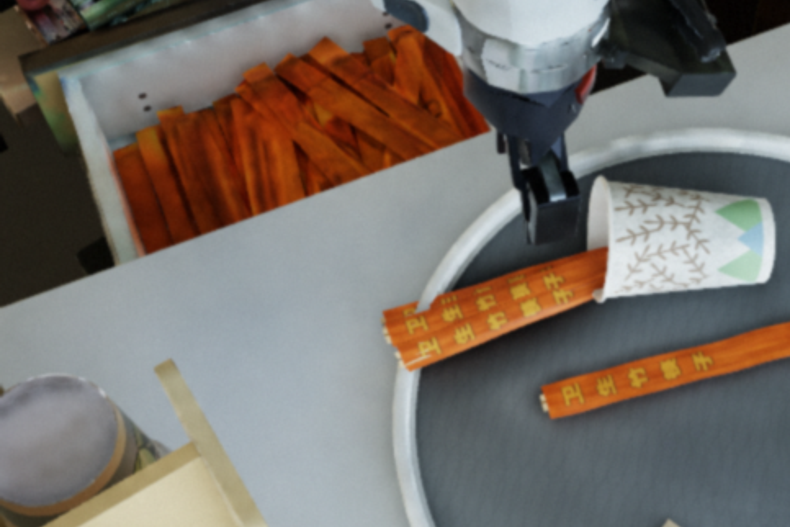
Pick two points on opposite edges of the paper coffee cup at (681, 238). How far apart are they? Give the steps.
Real size ≈ 14.0 cm
Edge pixels: (587, 238), (774, 238)
Size in pixels = 774 - 587 = 187 px
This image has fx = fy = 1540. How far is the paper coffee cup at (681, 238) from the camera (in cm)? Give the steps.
Distance from the camera = focal length × real size / size in pixels = 1540 × 14.0 / 187 = 115.3 cm
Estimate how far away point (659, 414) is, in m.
1.071
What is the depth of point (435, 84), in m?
1.393
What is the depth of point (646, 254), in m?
1.055
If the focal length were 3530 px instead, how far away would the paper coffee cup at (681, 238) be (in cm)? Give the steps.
Distance from the camera = focal length × real size / size in pixels = 3530 × 14.0 / 187 = 264.3 cm
